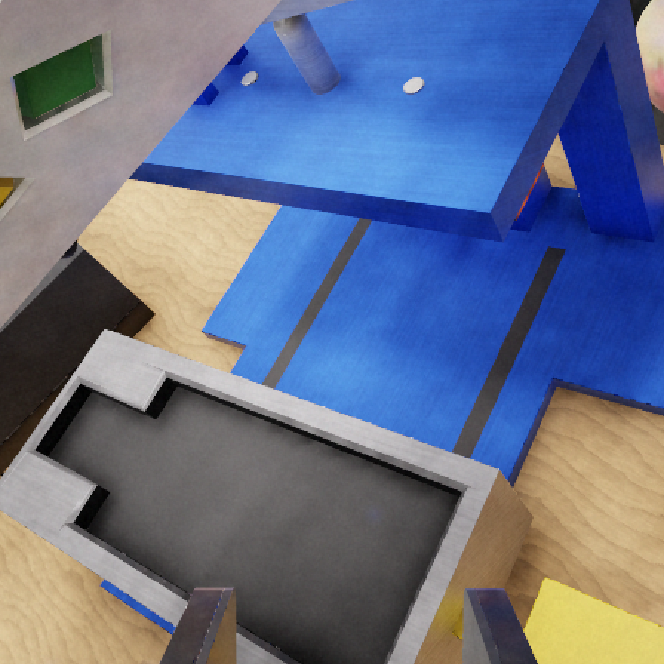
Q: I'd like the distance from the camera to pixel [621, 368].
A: 294 mm
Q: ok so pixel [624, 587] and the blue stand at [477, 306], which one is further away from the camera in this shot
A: the blue stand at [477, 306]
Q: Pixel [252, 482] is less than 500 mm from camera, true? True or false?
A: true
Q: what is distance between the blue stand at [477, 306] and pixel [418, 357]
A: 33 mm
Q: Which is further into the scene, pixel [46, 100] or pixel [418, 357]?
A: pixel [418, 357]
